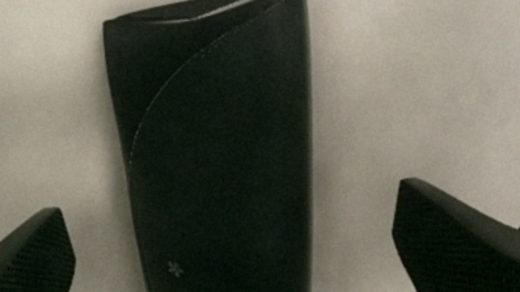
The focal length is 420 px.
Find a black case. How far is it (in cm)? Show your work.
Position in the image: (215, 286)
Edges: (131, 214), (314, 195)
Size in pixels = √((314 - 131)² + (214 - 195)²) = 184 px
Real size ≈ 6.1 cm
Depth = focal length × real size / size in pixels = 420 × 6.1 / 184 = 13.9 cm
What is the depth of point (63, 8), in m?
0.150
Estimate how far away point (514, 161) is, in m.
0.165
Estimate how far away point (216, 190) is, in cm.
12.3
